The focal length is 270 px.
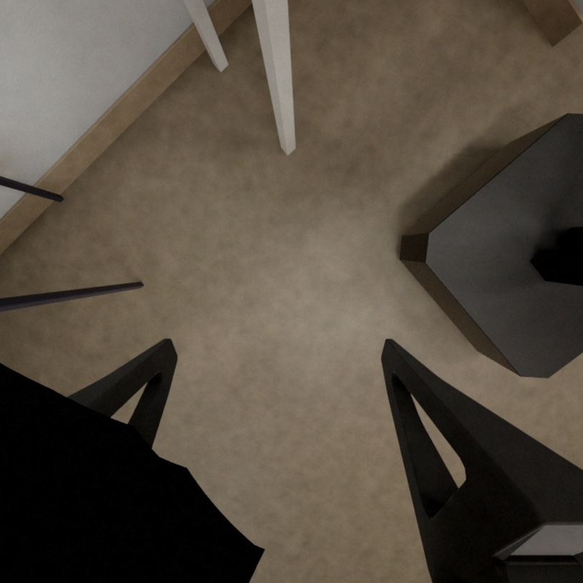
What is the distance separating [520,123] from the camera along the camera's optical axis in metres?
0.925

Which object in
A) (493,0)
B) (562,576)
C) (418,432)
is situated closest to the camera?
(562,576)

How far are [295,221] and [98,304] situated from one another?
2.841 feet

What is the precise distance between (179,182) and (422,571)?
2.018 metres

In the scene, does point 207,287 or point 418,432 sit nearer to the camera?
point 418,432

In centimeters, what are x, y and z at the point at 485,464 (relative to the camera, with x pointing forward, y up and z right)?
(6.2, -4.0, 4.5)

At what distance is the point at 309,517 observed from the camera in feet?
4.049

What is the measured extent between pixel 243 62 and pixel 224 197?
47.3cm

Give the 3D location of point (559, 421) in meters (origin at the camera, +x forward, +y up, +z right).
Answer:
(1.113, -0.544, 1.136)

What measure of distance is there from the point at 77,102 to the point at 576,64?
166.5 cm

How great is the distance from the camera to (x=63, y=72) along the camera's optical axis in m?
0.706

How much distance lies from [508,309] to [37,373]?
1794 mm

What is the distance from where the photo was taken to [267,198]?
3.295 feet

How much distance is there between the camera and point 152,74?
869 millimetres

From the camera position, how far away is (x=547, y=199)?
0.733m

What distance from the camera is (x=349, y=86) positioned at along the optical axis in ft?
3.041

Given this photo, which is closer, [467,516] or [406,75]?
[467,516]

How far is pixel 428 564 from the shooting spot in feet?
0.297

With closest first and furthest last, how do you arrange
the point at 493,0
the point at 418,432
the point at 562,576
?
the point at 562,576 → the point at 418,432 → the point at 493,0

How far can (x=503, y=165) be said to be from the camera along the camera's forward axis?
74.5 centimetres

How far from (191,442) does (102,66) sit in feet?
4.512

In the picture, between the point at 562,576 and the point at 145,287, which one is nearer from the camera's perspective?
the point at 562,576

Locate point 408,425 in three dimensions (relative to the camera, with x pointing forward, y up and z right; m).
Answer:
(0.106, -0.053, 0.047)
